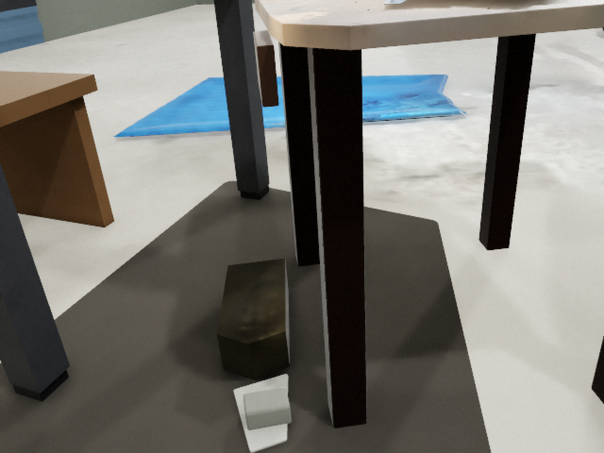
[INFO] nearest to cam (the dark elongated block at (249, 295)|the blue tarp mat at (404, 90)): the dark elongated block
[INFO] more distant of pixel (9, 390) / pixel (88, 153): pixel (88, 153)
[INFO] the dark elongated block at (249, 295)–pixel (229, 341) distance: 0.09 m
[INFO] pixel (229, 341) range from camera: 0.71 m
